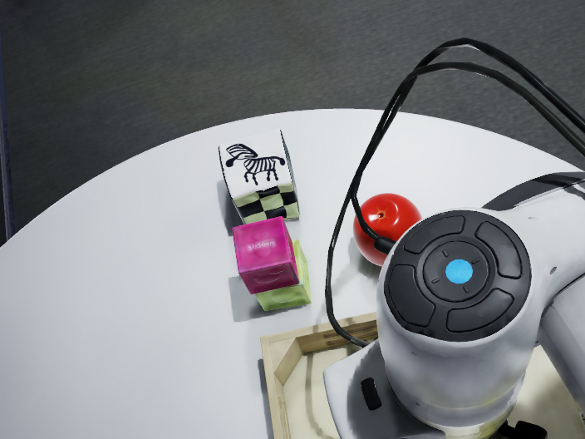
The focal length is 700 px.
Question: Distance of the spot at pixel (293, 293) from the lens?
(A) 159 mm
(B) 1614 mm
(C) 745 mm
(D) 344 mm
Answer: (C)

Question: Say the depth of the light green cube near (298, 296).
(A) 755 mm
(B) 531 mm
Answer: (A)

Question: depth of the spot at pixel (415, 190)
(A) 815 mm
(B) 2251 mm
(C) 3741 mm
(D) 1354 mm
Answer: (A)

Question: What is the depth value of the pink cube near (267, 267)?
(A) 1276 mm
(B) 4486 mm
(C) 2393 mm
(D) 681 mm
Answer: (D)

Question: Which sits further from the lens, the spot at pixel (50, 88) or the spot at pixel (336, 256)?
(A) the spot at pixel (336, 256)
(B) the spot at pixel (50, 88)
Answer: (B)

